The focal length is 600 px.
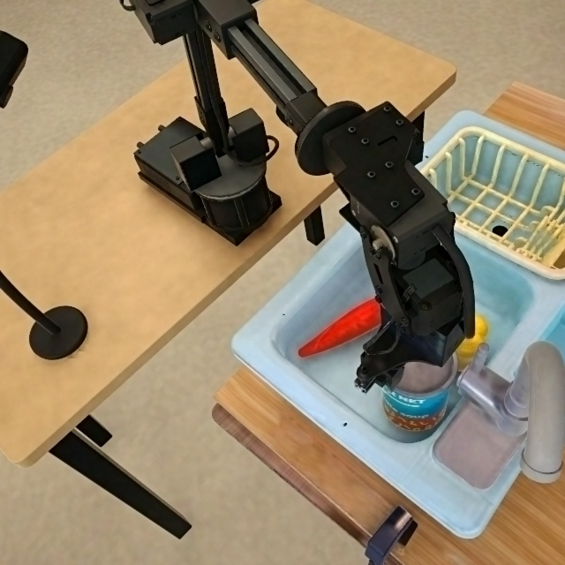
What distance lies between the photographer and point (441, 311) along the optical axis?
338mm

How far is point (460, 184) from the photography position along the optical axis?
0.697 metres

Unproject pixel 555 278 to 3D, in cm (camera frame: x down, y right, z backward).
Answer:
(-0.4, 24.8, -54.9)

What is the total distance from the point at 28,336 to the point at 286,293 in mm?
357

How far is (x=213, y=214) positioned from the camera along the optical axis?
75.4cm

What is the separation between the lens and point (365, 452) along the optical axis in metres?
0.493

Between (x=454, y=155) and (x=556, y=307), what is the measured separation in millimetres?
218

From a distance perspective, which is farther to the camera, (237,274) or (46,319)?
(237,274)

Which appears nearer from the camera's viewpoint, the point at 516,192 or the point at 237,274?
the point at 516,192

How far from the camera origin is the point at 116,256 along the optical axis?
0.795 m

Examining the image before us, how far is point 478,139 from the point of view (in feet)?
2.188

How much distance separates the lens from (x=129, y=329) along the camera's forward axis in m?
0.729

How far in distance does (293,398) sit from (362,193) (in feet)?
0.853

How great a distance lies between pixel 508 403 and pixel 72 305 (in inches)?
21.21

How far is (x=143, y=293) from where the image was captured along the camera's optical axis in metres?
0.756

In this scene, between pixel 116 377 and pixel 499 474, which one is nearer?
pixel 499 474

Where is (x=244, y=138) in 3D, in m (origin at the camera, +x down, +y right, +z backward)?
(-0.165, -0.043, -0.690)

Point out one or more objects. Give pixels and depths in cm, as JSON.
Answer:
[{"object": "yellow dish rack", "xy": [556, 252], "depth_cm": 57.1}, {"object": "orange red carrot", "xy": [343, 330], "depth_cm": 59.6}, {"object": "gray faucet spout", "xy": [538, 382], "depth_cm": 34.2}, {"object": "gray faucet handle", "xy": [476, 365], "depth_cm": 45.5}, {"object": "dark blue clamp", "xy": [376, 553], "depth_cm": 48.9}]
